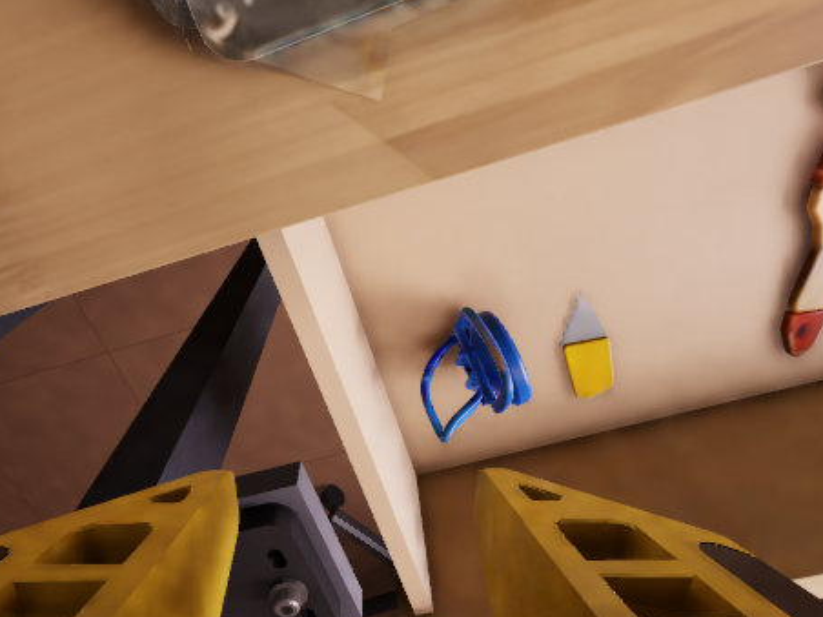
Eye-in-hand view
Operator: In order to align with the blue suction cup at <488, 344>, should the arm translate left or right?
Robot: right
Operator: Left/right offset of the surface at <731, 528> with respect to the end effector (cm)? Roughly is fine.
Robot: right 20
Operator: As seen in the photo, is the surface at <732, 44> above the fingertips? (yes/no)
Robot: yes
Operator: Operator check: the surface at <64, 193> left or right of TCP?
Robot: left
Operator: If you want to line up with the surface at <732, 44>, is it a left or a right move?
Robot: right
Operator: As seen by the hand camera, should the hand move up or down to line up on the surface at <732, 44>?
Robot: up
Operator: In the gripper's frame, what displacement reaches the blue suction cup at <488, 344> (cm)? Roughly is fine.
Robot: right 7 / down 5 / forward 15
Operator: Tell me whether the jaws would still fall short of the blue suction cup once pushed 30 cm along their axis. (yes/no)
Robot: no
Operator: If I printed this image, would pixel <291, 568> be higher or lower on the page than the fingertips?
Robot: lower
